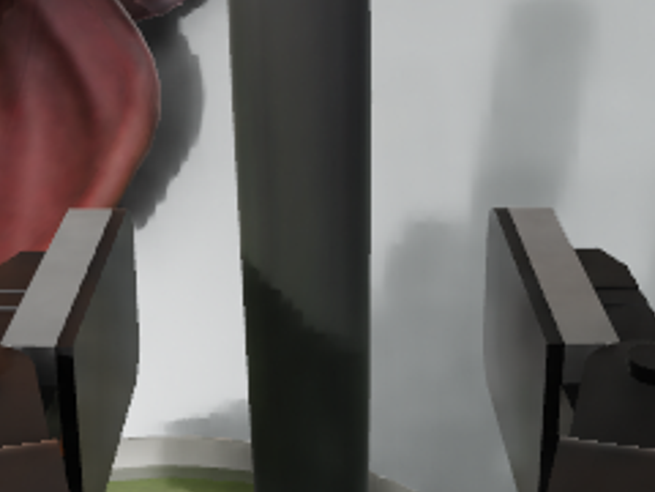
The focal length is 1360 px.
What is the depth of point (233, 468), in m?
0.194
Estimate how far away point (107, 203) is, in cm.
25.6
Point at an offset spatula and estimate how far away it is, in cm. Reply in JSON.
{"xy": [285, 162], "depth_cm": 16.4}
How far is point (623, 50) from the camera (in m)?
0.282
